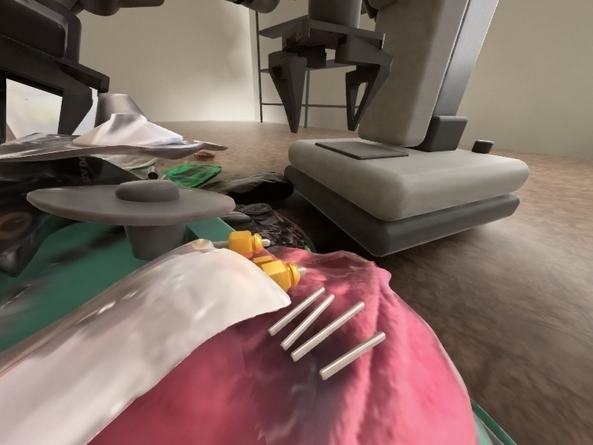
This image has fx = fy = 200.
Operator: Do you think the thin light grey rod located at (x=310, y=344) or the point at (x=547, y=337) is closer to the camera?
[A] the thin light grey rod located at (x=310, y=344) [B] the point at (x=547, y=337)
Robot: A
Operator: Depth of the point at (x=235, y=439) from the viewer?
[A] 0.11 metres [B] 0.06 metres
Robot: B
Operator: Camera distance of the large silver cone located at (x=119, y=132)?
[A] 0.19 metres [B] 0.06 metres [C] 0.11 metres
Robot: C
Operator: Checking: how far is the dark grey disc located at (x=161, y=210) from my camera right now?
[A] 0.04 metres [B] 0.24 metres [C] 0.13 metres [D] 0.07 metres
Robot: C
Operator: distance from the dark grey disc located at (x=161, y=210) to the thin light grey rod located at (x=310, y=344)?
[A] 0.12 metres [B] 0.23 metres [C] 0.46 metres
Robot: A
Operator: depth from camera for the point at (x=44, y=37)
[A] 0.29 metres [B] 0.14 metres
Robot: B
